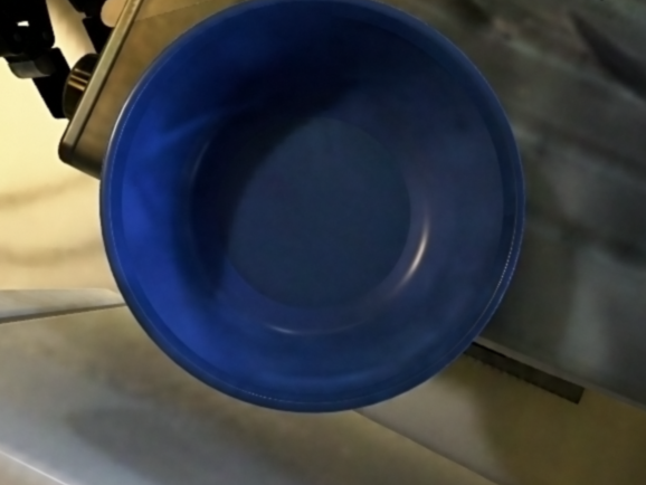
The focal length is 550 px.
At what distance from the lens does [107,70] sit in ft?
0.632

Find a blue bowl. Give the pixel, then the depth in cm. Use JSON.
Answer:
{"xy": [264, 169], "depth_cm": 18.9}

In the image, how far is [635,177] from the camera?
0.198 meters

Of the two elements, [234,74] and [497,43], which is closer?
[234,74]

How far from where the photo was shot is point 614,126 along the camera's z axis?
198mm

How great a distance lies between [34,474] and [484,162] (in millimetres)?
148

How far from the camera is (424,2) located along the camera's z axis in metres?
0.199

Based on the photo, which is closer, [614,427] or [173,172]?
[173,172]

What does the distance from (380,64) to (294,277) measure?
0.075m

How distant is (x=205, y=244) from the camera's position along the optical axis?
0.185m

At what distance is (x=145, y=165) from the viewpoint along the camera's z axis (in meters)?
0.165

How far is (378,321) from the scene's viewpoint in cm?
18.2

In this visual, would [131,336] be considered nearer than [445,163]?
No

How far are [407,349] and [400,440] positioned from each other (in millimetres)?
256

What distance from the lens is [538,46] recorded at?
20.0 centimetres

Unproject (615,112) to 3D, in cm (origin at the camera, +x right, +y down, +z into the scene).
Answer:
(10.7, -4.7, 19.8)

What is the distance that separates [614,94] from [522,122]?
36 millimetres

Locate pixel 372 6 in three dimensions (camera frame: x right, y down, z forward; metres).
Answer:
(0.014, -0.067, 0.155)
